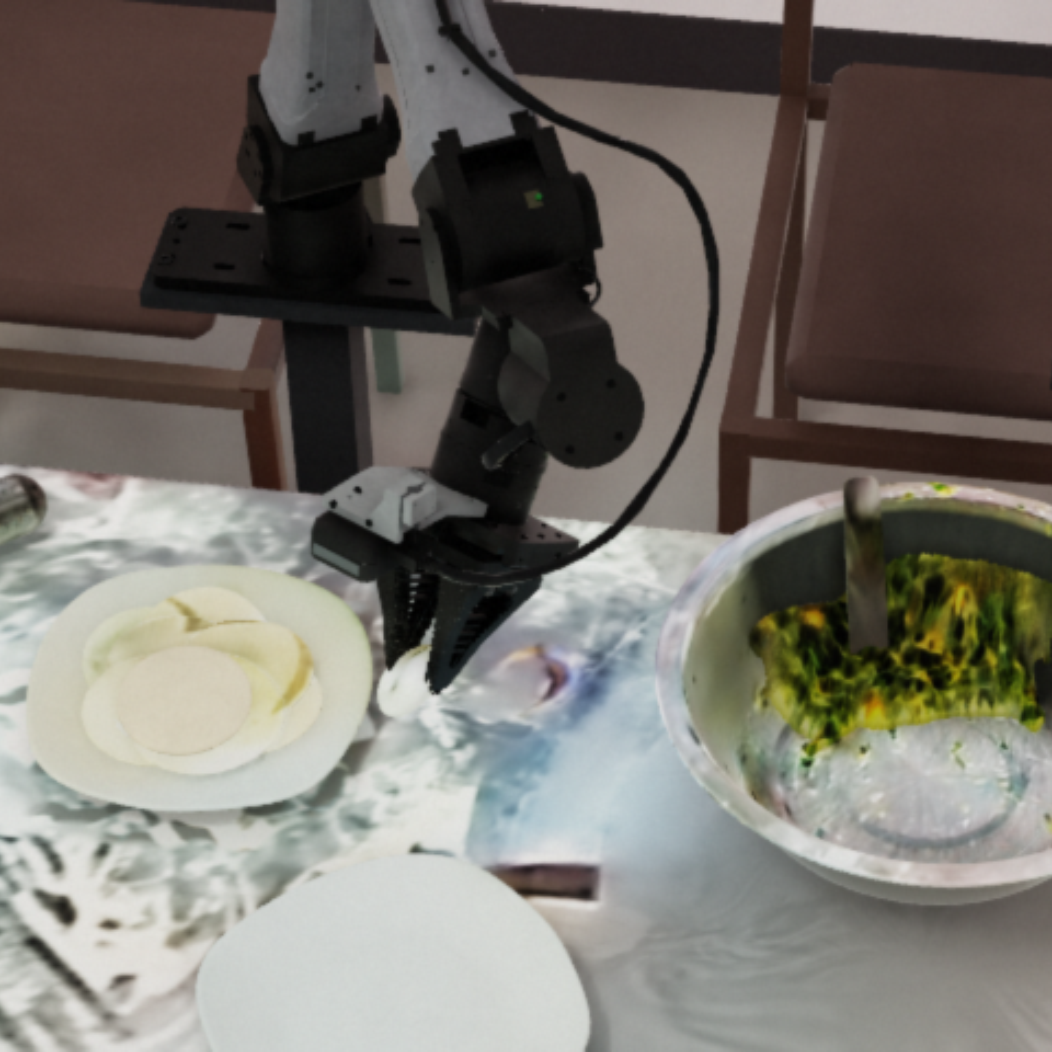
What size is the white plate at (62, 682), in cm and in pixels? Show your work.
Physical span ≈ 18.8 cm
Edges: (29, 688), (372, 688)
Apparent span = 372 - 29 = 343 px
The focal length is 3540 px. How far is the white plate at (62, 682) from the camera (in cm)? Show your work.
Depth = focal length × physical span / apparent span = 3540 × 18.8 / 343 = 194.0 cm
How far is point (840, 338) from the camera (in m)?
2.440
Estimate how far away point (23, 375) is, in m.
2.505
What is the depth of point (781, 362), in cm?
293.8
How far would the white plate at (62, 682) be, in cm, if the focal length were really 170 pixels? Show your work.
Depth = focal length × physical span / apparent span = 170 × 18.8 / 343 = 9.3 cm
